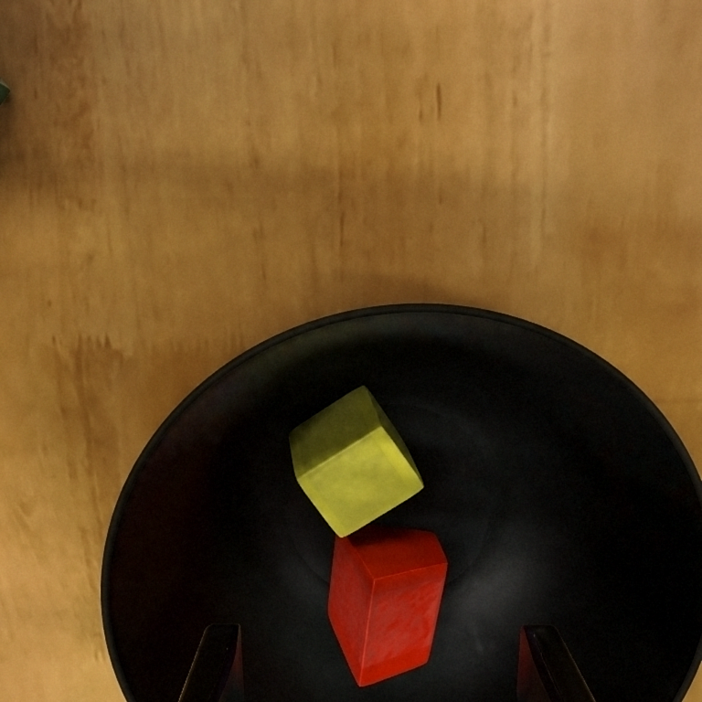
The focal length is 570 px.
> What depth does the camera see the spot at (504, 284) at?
Looks like 20.8 cm.
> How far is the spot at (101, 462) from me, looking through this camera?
I'd say 21.8 cm.
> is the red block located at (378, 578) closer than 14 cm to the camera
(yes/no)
No
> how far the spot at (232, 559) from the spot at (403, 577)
They're about 6.7 cm apart.
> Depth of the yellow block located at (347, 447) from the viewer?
Around 18.4 cm.
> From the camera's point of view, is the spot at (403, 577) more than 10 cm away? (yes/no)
Yes
